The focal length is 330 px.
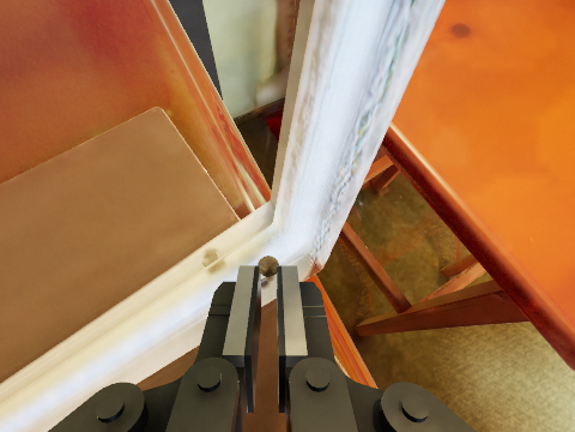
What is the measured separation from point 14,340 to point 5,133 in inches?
4.77

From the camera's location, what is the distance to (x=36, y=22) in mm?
210

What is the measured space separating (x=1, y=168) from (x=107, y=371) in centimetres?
13.3

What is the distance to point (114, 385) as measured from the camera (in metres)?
0.067

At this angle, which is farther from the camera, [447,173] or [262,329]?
[447,173]

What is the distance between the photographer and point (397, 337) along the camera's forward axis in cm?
91.2

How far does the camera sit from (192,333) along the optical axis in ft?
0.435

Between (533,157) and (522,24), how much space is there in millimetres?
152

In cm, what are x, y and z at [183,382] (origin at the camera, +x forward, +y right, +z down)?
(6.9, -2.2, 3.5)

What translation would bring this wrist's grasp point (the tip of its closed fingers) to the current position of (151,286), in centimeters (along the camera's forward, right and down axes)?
(3.0, -5.1, 0.2)

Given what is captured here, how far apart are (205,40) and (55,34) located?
10.71 inches

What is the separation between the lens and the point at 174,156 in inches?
6.30

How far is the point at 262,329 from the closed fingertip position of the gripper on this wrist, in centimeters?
3.4

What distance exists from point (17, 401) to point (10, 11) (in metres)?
0.240

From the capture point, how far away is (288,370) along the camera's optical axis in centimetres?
7.8

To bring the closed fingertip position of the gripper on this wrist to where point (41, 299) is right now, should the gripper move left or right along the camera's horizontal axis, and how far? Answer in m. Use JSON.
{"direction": "left", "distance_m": 0.097}

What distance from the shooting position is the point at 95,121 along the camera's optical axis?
18.8 cm

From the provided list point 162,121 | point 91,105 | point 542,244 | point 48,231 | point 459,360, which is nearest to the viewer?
point 48,231

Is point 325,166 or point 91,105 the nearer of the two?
point 325,166

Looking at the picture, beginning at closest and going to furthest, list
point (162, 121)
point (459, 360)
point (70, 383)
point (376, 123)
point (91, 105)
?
point (376, 123) < point (70, 383) < point (162, 121) < point (91, 105) < point (459, 360)

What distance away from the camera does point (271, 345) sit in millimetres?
134

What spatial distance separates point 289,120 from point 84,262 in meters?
0.111

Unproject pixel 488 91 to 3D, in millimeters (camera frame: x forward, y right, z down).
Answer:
(295, 174, -108)

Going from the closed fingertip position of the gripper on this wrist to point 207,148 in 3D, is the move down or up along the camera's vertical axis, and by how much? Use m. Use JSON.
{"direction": "up", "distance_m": 0.066}

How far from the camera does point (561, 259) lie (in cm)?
24.3

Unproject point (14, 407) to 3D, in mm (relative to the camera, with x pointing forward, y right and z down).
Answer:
(115, -97, 68)

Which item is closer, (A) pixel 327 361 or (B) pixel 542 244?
(A) pixel 327 361
